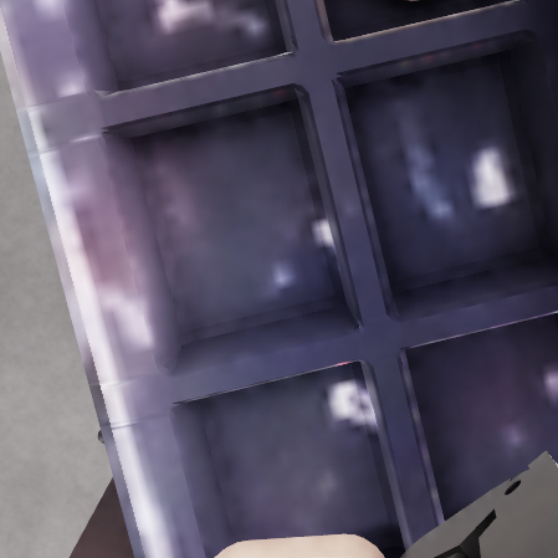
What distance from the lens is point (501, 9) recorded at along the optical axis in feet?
0.56

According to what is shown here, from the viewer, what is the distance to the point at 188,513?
206mm

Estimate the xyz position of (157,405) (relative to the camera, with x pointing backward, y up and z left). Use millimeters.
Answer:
(-200, -33, 32)

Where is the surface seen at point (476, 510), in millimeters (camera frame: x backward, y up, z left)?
(-139, -44, -39)

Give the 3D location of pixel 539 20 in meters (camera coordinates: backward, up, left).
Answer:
(-0.170, 0.069, -0.070)

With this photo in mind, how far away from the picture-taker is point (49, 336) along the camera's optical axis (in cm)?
42.8

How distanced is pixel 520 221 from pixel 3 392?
1.104 feet

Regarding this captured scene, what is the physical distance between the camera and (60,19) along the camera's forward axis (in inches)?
7.01

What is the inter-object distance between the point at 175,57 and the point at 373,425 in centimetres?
12.6

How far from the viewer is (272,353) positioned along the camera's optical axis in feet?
0.64

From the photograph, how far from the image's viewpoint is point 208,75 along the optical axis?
0.588 feet

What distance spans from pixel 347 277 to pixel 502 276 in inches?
1.84

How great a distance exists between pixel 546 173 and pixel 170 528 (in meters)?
0.14

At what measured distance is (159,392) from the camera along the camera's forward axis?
0.20 metres

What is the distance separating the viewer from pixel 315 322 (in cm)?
20.4

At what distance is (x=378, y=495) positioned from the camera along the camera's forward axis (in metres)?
0.23

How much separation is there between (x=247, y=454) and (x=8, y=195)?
0.26 metres
